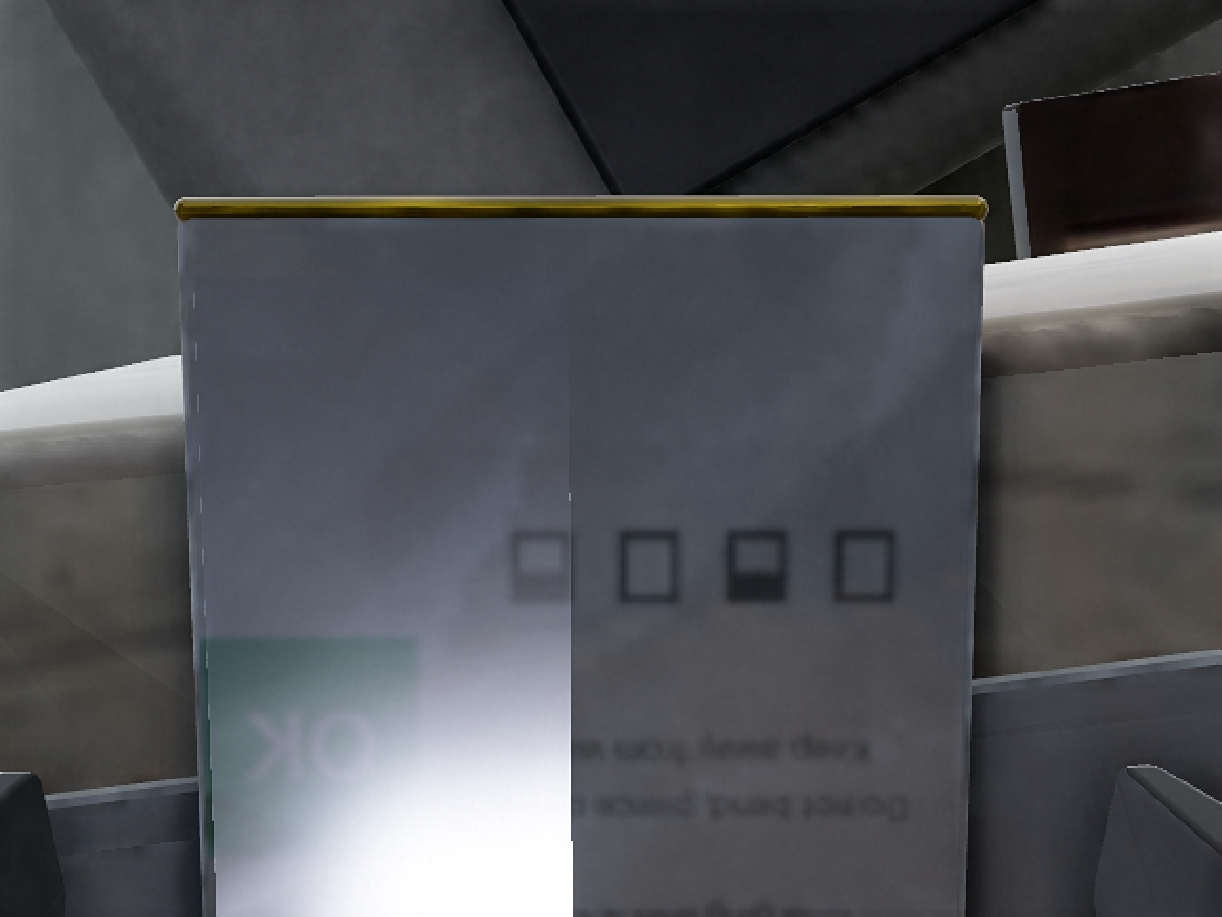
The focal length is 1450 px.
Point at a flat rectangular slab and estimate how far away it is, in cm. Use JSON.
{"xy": [394, 449], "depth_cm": 11.8}
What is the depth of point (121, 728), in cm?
12.9
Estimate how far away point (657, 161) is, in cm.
47.2
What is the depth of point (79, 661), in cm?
12.8
